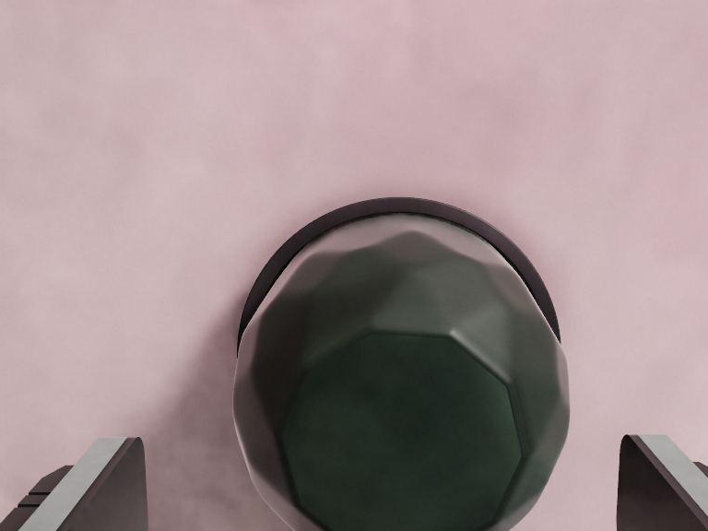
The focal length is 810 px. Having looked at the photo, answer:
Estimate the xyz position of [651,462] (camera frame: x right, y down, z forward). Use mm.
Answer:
(47, 31, 128)

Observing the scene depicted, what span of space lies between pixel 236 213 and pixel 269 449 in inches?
3.25

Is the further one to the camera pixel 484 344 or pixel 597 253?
pixel 597 253

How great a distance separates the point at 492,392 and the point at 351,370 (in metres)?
0.026

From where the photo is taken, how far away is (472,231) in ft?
0.693

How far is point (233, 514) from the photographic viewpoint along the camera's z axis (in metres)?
0.235

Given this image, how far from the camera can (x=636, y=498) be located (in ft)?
0.444

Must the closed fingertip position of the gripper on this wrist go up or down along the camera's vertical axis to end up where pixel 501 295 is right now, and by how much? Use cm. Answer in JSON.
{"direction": "up", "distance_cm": 3.3}

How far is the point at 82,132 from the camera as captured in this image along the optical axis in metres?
0.219

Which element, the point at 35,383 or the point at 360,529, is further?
the point at 35,383

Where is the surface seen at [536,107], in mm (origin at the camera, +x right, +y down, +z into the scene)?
(48, -42, 213)

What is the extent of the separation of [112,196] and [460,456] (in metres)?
0.122

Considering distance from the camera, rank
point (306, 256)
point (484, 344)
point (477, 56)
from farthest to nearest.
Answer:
point (477, 56), point (306, 256), point (484, 344)

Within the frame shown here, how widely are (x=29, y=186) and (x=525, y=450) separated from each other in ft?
0.491

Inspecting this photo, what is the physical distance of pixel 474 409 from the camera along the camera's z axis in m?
0.150

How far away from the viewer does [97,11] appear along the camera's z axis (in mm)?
213

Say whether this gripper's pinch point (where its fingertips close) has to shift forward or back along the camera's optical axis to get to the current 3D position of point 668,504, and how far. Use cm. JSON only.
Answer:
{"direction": "back", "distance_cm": 3.1}

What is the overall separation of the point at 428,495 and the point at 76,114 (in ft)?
0.448

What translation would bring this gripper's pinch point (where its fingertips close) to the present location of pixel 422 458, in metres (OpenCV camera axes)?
(0.008, -0.002, 0.001)

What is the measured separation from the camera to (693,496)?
0.116 m

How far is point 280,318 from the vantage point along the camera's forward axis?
0.162 m

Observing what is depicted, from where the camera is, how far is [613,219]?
21.7cm

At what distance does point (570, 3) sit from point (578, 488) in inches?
5.23

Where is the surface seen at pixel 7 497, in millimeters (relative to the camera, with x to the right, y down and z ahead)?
(-100, 67, 238)

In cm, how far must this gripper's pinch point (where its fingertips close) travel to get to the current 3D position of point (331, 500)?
1.2

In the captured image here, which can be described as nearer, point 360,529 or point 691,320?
point 360,529

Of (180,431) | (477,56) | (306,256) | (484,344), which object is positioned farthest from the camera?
(180,431)
